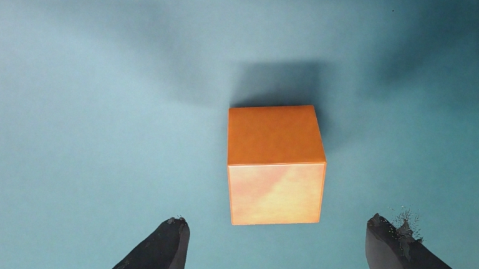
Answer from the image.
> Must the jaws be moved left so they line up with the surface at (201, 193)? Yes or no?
Yes.
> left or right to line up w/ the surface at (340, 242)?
Right.
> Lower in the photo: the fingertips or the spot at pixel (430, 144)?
The fingertips.
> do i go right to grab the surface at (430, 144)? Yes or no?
Yes.
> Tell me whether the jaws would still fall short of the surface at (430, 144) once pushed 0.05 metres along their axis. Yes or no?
No.
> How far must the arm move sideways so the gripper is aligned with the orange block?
0.002 metres to the right.
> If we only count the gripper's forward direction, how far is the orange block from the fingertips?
About 0.008 metres.
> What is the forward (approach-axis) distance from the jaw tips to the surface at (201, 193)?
About 0.033 metres.
